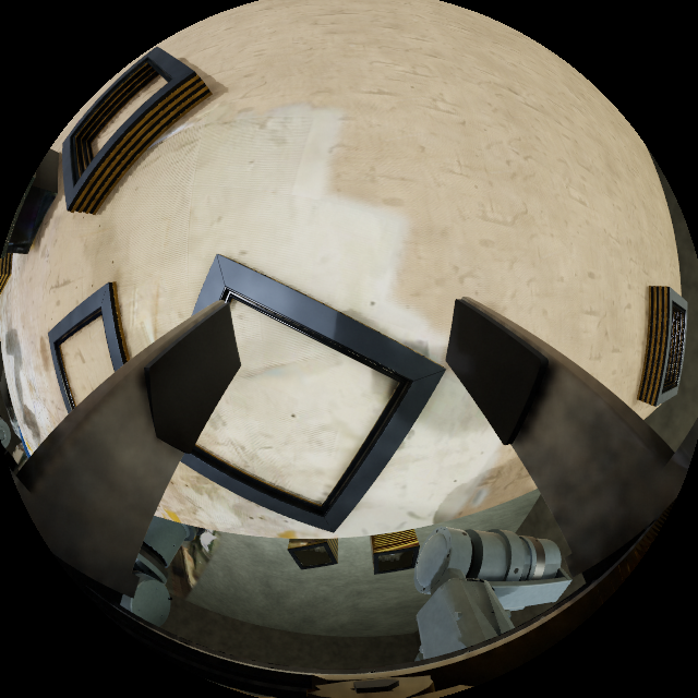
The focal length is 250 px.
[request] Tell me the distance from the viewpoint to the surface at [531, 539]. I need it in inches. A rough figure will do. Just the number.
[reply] 6
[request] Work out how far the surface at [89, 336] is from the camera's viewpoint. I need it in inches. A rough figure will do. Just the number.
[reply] 7
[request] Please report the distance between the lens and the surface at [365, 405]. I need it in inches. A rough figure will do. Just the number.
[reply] 8
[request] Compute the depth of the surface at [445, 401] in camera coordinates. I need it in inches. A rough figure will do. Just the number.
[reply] 8
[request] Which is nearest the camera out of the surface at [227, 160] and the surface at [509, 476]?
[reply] surface at [227, 160]
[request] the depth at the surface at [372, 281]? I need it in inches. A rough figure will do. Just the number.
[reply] 7
